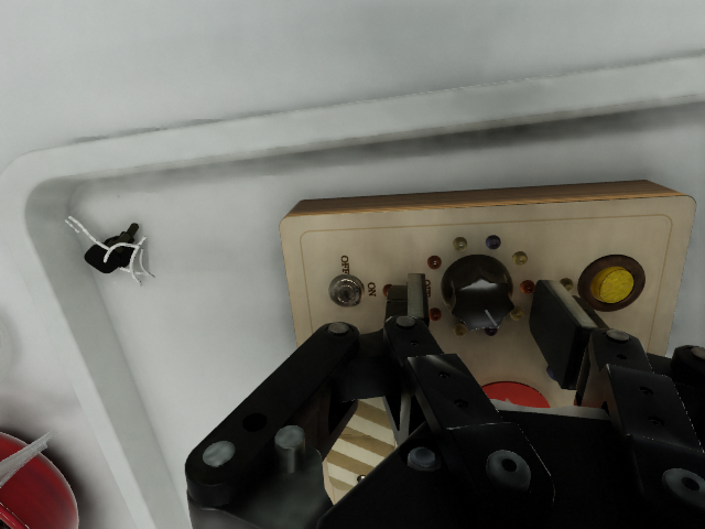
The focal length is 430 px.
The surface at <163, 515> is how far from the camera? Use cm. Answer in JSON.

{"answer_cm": 26.1}

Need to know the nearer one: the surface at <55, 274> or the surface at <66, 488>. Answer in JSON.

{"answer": "surface at <55, 274>"}

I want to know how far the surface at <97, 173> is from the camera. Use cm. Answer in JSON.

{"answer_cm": 18.0}

